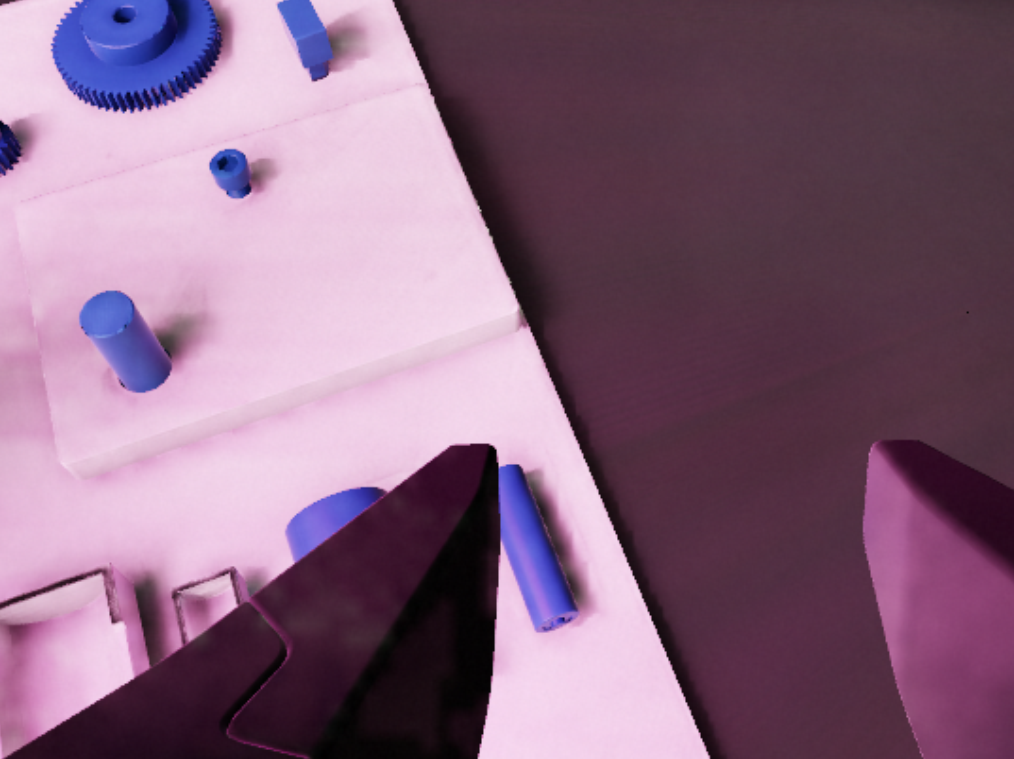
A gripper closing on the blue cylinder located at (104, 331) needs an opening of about 1.5 cm.
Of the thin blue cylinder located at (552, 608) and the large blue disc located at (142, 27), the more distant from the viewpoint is the large blue disc.
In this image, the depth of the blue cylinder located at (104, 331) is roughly 35.4 cm.
